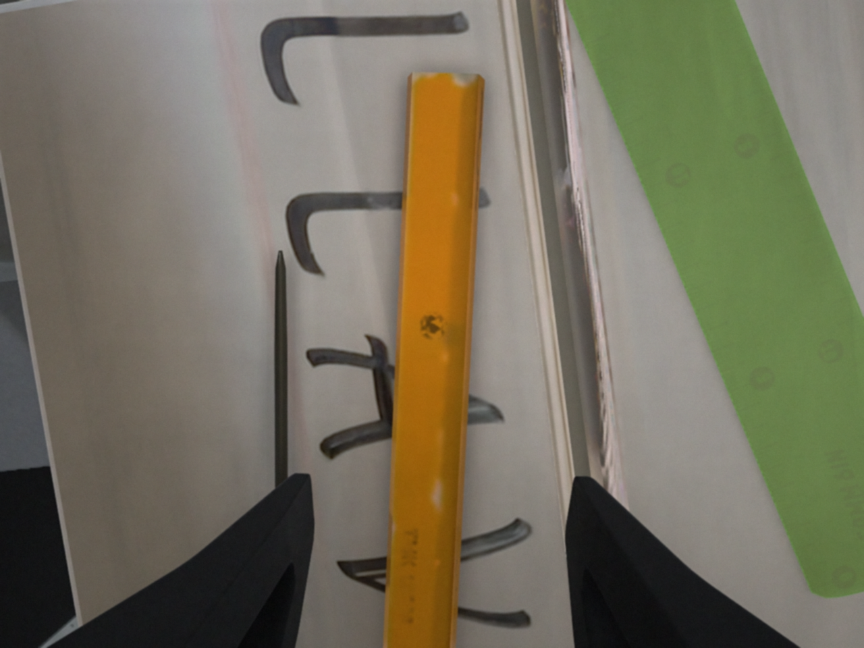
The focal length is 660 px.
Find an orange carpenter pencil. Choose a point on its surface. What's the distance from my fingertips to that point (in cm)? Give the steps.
Where the fingertips would meet: pixel (439, 503), depth ~ 11.5 cm
Orange carpenter pencil: pixel (427, 584), depth ~ 14.9 cm
Ahead = object depth - fingertip depth = 14.9 - 11.5 = 3.4 cm
Right of the fingertips ~ -0.2 cm
Down from the fingertips ~ 2.8 cm
Total distance = sqrt(ahead**2 + right**2 + down**2) = sqrt(3.4**2 + (-0.2)**2 + 2.8**2) = 4.4 cm
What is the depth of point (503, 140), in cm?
14.9
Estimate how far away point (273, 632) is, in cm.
9.9
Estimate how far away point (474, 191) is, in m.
0.143
